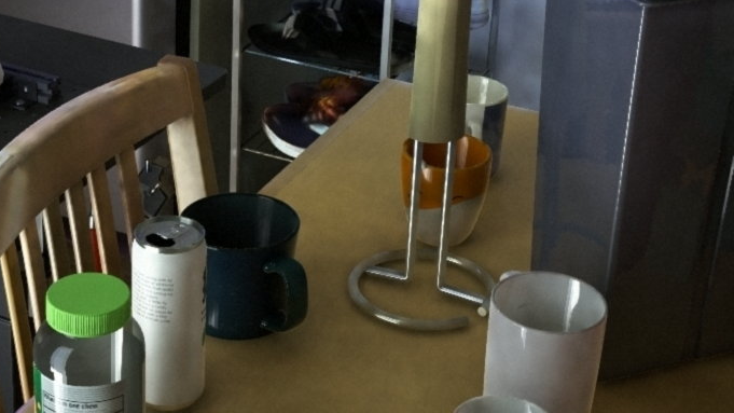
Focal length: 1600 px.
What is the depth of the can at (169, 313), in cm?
124.9
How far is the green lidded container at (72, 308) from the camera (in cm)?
111.1
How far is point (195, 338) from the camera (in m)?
1.247
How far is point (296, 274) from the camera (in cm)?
132.9
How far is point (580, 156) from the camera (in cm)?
129.2
